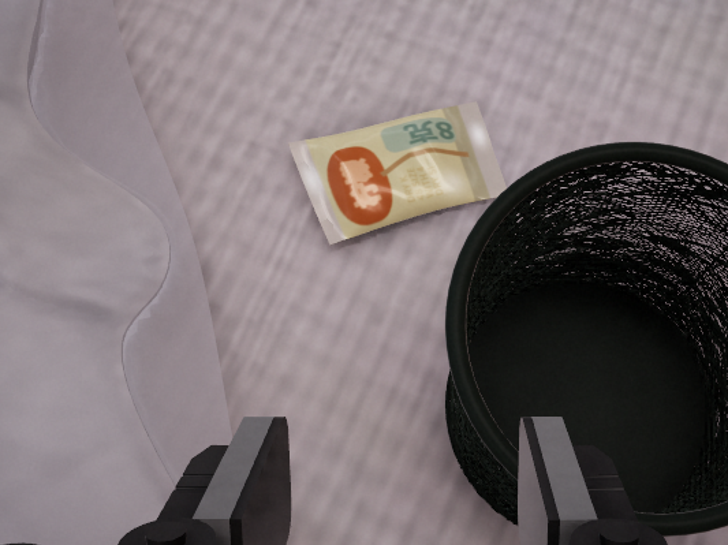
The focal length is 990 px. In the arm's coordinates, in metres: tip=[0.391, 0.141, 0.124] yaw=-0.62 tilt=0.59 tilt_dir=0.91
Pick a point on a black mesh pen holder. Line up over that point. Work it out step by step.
Black mesh pen holder: at (597, 379)
Going straight down, the gripper lands at: (405, 534)
Gap right in the image: about 0.060 m
Gap up in the image: about 0.047 m
Image right, in the arm's axes = (cos(yaw), sin(yaw)) = (cos(-0.62), sin(-0.62)) = (0.814, -0.581)
Image up, in the arm's axes = (-sin(yaw), cos(yaw)) = (0.581, 0.814)
Move = gap right * image right + gap up * image up = 0.060 * (0.814, -0.581) + 0.047 * (0.581, 0.814) = (0.076, 0.003) m
Target = tip + move = (0.391, 0.141) + (0.076, 0.003) = (0.467, 0.144) m
Length of the move = sqrt(0.076^2 + 0.003^2) = 0.076 m
Already lined up (within 0.02 m)? 0.076 >= 0.02, so no
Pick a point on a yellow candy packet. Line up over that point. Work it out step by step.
Yellow candy packet: at (389, 163)
Going straight down, the gripper lands at: (405, 534)
Gap right in the image: about -0.006 m
Gap up in the image: about 0.119 m
Image right, in the arm's axes = (cos(yaw), sin(yaw)) = (cos(-0.62), sin(-0.62)) = (0.814, -0.581)
Image up, in the arm's axes = (-sin(yaw), cos(yaw)) = (0.581, 0.814)
Move = gap right * image right + gap up * image up = -0.006 * (0.814, -0.581) + 0.119 * (0.581, 0.814) = (0.064, 0.100) m
Target = tip + move = (0.391, 0.141) + (0.064, 0.100) = (0.455, 0.241) m
Length of the move = sqrt(0.064^2 + 0.100^2) = 0.119 m
Already lined up (within 0.02 m)? 0.119 >= 0.02, so no
